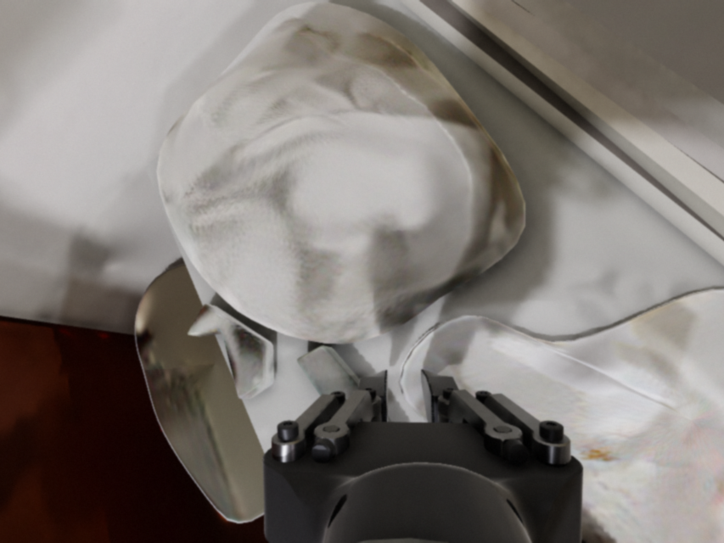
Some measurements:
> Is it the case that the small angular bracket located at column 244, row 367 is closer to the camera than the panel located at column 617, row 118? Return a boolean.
False
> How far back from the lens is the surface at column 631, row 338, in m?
Approx. 0.201 metres
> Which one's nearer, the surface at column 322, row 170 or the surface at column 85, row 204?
The surface at column 322, row 170
